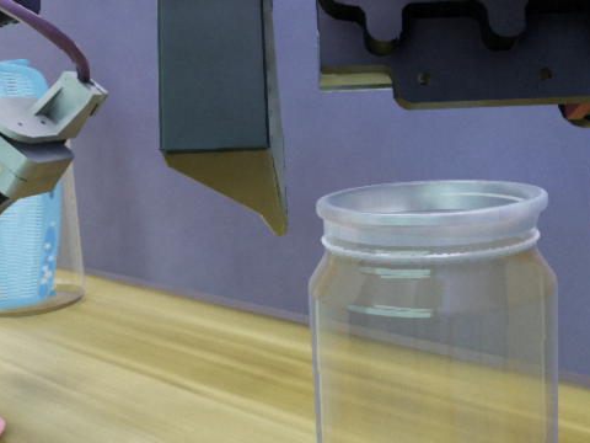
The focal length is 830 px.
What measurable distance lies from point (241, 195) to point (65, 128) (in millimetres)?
258

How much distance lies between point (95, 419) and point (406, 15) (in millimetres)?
352

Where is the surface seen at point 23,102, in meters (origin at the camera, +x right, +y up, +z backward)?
(-0.138, 0.061, -0.421)

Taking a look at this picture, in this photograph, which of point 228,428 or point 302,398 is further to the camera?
point 302,398

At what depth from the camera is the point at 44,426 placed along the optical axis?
0.431m

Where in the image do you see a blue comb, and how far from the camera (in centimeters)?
[36, 89], 67.4 centimeters

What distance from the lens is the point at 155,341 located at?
563 millimetres

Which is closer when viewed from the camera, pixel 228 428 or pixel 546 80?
pixel 546 80

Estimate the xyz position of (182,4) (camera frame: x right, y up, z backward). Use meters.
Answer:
(-0.022, 0.042, -0.159)

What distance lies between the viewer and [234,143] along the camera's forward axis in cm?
15.2

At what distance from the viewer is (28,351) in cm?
55.7

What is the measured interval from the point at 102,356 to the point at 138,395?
0.081m

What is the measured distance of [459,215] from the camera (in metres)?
0.239

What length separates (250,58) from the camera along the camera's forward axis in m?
0.157

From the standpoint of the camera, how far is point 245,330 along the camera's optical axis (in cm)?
57.6

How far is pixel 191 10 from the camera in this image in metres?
0.159

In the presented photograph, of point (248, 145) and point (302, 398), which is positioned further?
point (302, 398)

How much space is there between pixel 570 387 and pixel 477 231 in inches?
9.30
